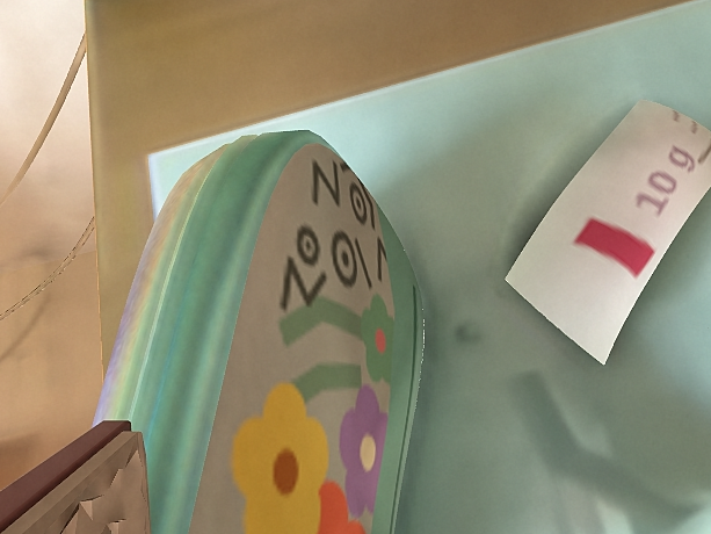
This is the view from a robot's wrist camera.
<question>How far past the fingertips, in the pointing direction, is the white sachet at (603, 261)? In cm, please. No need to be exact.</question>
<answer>Approximately 16cm</answer>
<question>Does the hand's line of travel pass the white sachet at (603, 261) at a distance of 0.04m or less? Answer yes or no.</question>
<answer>No</answer>
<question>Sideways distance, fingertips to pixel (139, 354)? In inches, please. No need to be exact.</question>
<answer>Left 3in</answer>
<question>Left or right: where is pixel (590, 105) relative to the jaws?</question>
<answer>Right</answer>
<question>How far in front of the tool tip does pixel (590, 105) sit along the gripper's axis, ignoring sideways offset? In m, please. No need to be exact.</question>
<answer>Approximately 0.22m</answer>
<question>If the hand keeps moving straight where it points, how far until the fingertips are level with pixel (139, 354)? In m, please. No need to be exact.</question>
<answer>Approximately 0.06m</answer>
